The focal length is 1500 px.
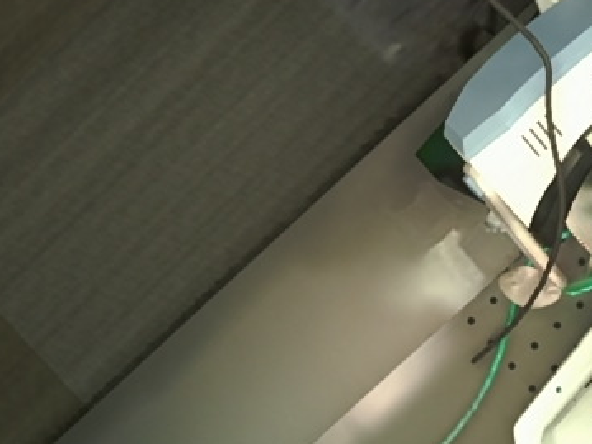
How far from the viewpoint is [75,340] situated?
7.126 feet

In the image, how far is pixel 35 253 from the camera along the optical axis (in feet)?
7.168

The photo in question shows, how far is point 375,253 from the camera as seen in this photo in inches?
49.88

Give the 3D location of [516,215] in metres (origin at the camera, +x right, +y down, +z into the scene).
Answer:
(0.161, -0.005, 1.084)

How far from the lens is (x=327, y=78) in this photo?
6.995 ft

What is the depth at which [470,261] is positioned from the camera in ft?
4.118

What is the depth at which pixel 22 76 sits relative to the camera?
2197 millimetres

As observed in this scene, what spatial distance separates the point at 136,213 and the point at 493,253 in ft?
3.267

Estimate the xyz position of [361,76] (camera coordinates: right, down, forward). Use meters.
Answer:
(0.094, -0.205, 2.125)

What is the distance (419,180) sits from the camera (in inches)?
49.75

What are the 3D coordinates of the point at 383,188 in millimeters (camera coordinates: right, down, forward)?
(74, -28, 1268)

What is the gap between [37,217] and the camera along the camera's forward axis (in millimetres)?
2186

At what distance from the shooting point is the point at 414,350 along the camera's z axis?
4.132 feet
